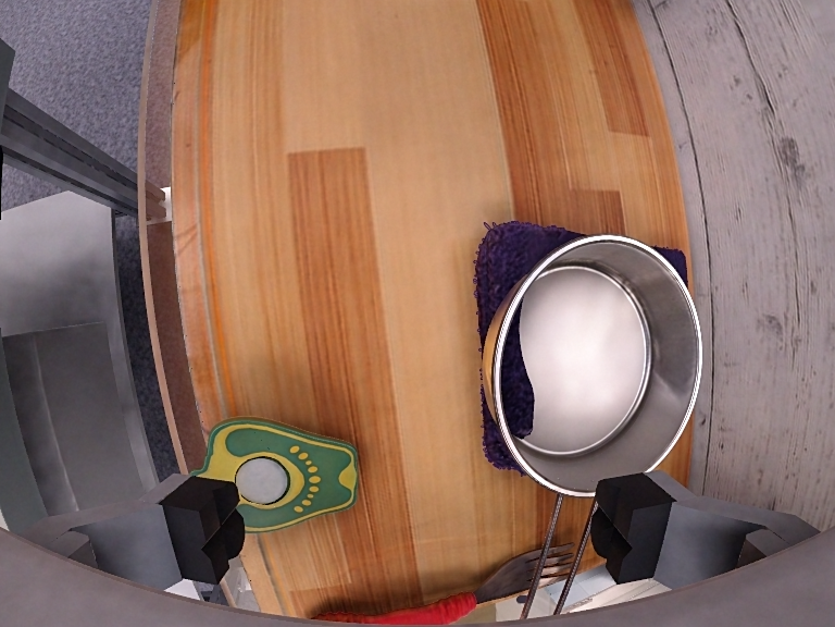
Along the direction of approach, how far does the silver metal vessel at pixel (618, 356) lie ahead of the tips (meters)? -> 0.091 meters
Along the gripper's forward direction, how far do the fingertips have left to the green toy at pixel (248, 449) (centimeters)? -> 4.6 centimeters
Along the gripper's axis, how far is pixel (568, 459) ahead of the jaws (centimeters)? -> 8.2 centimeters
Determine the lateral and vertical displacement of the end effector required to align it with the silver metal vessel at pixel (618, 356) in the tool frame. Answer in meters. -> Right: 0.087 meters; up: 0.019 meters
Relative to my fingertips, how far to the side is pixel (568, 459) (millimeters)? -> Right: 63 millimeters
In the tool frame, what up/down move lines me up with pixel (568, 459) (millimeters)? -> Down: 24 millimeters
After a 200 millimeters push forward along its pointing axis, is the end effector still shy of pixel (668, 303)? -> Nope
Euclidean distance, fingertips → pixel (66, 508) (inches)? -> 16.2 inches
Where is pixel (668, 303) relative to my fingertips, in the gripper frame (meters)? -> Right: 0.105 meters; up: 0.043 meters; forward: 0.079 meters
